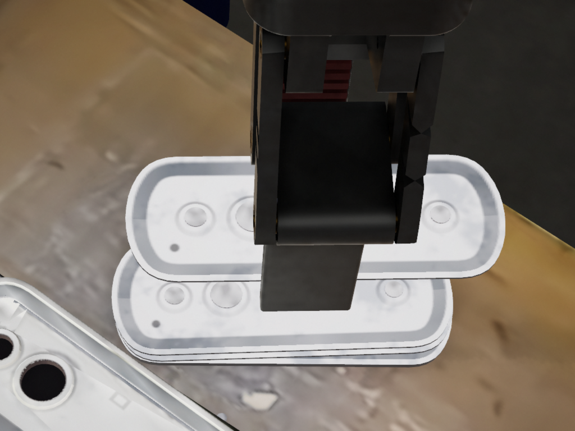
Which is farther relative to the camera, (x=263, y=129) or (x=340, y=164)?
(x=340, y=164)

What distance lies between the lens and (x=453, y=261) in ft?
1.334

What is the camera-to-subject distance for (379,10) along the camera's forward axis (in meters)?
0.265

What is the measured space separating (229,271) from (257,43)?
10.7cm

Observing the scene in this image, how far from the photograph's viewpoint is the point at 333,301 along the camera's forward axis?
0.395m

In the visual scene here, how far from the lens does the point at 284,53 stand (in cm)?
28.2

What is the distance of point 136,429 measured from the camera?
1.288 ft

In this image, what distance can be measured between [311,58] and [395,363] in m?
0.190

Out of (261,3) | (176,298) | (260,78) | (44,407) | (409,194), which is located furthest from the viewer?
(176,298)

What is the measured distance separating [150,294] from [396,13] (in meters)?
0.207

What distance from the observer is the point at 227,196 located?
413mm

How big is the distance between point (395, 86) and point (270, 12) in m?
0.034

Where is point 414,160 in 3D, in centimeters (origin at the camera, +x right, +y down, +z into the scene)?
(2.5, -1.1, 30.4)

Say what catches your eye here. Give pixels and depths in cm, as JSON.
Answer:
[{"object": "white plate", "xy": [212, 250], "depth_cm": 40.4}]

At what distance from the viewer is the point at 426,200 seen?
0.416 meters

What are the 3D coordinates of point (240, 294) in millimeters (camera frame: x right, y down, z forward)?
(-14, 23, 456)

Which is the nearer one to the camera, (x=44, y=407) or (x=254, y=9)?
(x=254, y=9)

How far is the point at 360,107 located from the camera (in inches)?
12.94
